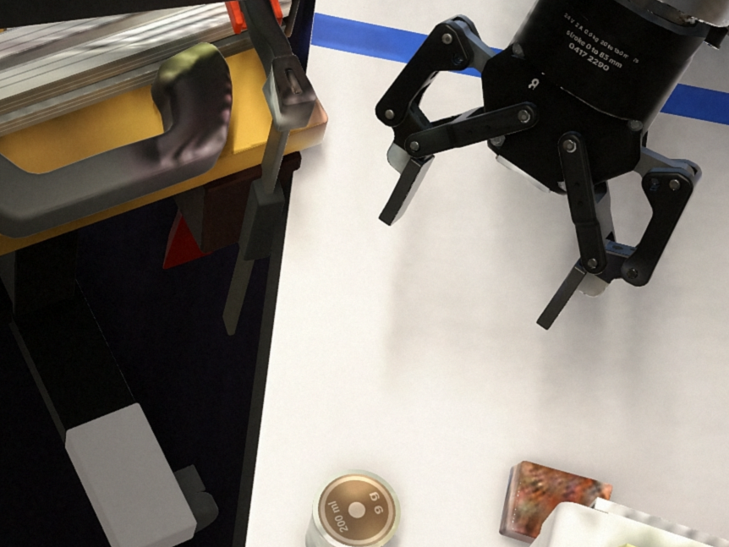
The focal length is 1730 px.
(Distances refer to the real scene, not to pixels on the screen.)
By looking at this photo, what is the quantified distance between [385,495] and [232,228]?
22.5cm

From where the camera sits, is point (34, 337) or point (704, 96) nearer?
point (704, 96)

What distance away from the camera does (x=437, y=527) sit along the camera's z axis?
90.3cm

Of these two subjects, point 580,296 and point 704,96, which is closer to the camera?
point 580,296

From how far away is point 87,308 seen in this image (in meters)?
1.637

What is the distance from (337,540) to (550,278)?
0.226 m

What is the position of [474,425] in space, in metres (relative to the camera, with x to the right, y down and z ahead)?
(0.060, 0.082, 0.934)

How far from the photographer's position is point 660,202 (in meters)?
0.792

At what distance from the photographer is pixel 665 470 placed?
94.1cm

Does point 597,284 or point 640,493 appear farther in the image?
point 640,493

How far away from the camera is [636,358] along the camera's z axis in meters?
0.970

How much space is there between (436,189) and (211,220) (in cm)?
13.0

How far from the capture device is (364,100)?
1.018m

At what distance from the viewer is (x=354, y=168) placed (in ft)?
3.266

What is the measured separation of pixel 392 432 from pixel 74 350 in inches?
29.46

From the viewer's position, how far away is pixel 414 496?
90.9 cm

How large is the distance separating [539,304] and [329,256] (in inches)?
4.78

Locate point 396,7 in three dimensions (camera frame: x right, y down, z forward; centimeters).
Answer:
(1.9, -16.2, 105.4)

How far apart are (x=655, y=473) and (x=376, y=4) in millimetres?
331

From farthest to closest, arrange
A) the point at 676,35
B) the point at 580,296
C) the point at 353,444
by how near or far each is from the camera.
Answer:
the point at 580,296 > the point at 353,444 > the point at 676,35

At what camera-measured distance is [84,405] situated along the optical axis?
1.592 metres

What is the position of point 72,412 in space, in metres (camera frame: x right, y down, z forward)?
(-0.267, 0.127, 1.587)

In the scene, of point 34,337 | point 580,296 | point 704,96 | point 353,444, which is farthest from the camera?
point 34,337
